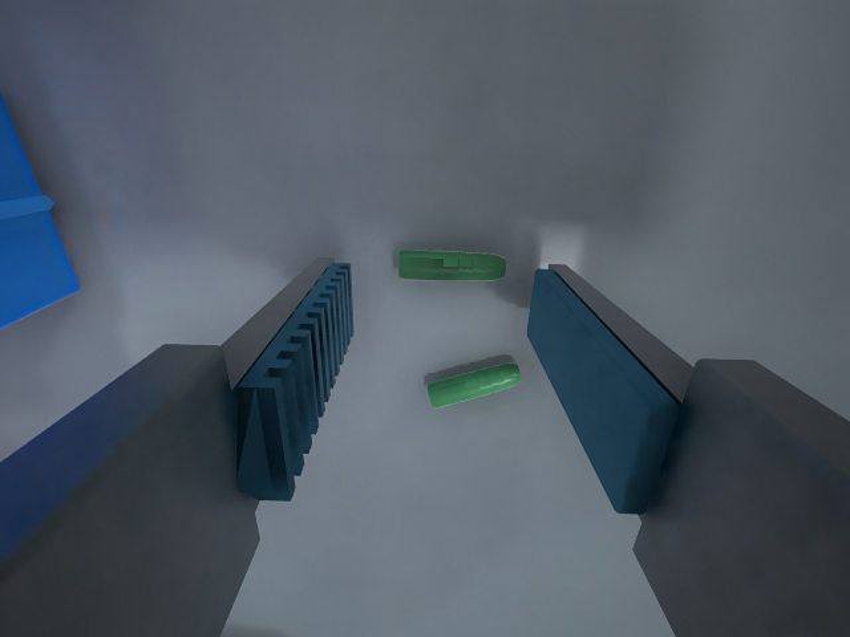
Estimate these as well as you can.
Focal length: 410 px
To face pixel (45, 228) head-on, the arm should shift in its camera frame up.
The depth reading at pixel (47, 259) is 0.092 m.
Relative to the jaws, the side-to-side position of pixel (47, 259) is 0.088 m left.
